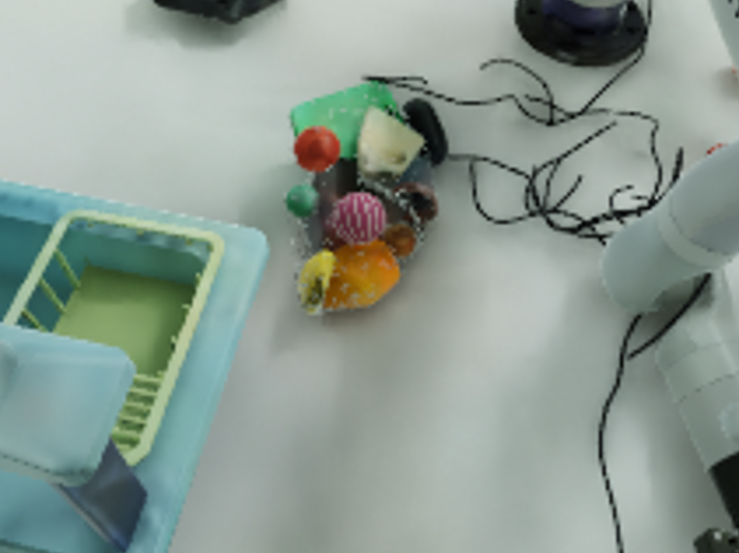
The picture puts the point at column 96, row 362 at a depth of 14 in.
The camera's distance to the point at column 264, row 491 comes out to 25 in.
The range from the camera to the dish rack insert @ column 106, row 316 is 25 in.
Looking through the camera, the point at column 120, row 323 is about 25 in away.
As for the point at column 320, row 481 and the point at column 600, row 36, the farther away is the point at column 600, row 36.
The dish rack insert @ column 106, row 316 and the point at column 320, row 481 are 8 in apart.
